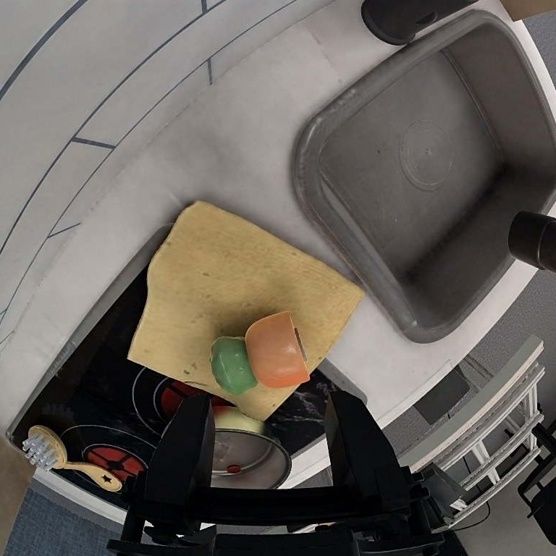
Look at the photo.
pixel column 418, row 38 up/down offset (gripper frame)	up 17.9 centimetres
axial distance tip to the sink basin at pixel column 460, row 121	17.0 centimetres
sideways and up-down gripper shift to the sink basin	right 17.8 centimetres and up 14.2 centimetres
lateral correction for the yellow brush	left
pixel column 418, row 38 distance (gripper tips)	22.1 centimetres
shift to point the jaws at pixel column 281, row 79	right 0.5 centimetres and up 13.6 centimetres
